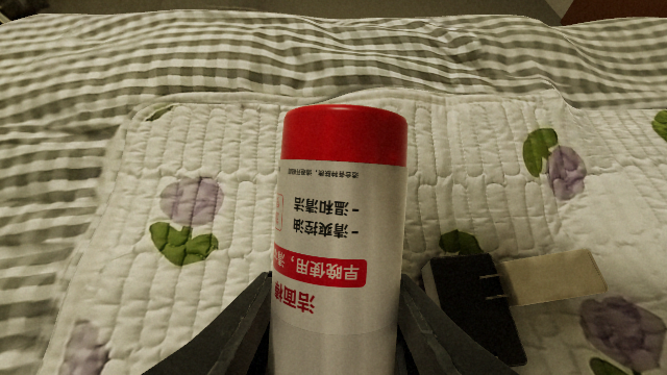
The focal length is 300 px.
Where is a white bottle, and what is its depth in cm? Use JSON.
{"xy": [314, 255], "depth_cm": 6.9}
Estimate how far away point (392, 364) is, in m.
0.078
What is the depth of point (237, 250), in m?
0.228
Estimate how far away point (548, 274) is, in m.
0.184
